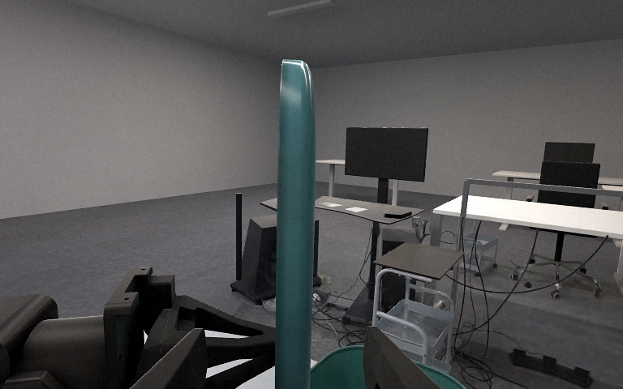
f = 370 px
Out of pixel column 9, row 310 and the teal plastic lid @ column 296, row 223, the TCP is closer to the teal plastic lid @ column 296, row 223.
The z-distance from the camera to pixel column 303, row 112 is 11.0 centimetres.
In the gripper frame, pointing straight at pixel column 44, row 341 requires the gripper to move down.
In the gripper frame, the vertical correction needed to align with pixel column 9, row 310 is 6.3 centimetres down.
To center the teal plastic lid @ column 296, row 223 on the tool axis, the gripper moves 0.4 centimetres to the right and 3.3 centimetres up.
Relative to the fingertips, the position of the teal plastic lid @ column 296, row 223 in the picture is higher.
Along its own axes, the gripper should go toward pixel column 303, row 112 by 0.7 centimetres to the right and 6.1 centimetres up.
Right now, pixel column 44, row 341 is 17.4 centimetres from the gripper tips.
